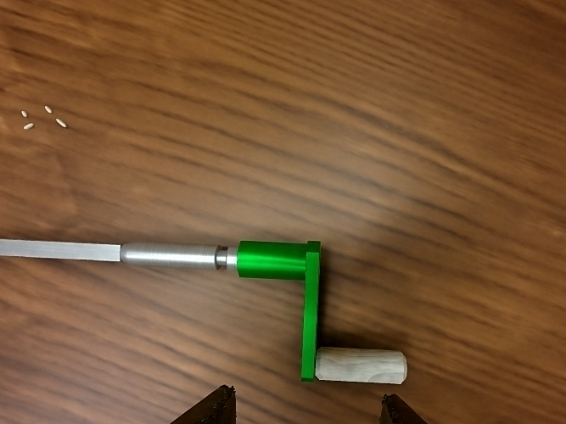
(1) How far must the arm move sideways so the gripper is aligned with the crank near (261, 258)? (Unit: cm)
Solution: About 2.4 cm to the left.
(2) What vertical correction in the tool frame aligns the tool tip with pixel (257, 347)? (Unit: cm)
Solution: Shift 2.3 cm down.
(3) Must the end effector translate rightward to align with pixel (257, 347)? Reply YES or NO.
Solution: NO.
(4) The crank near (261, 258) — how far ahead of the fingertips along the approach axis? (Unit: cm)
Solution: The crank near (261, 258) is 6.2 cm ahead.
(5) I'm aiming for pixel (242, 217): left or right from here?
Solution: I'm going with left.
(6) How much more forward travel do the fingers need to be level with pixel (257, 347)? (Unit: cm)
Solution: Around 6.5 cm forward.
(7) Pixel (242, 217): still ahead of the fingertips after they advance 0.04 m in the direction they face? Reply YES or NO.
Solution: YES.
